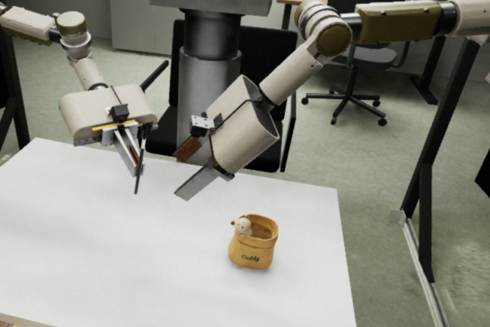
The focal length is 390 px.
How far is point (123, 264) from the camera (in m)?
0.71
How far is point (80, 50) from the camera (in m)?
0.75
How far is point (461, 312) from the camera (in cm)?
148.3
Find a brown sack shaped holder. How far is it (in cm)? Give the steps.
Location: (258, 255)
Edge pixels: (246, 267), (257, 214)
Apparent size = √((257 - 246)² + (267 - 214)²) = 54 px
Actual size ≈ 9.6 cm
Distance from the camera = focal length × actual size / apparent size = 390 × 9.6 / 54 = 69.3 cm
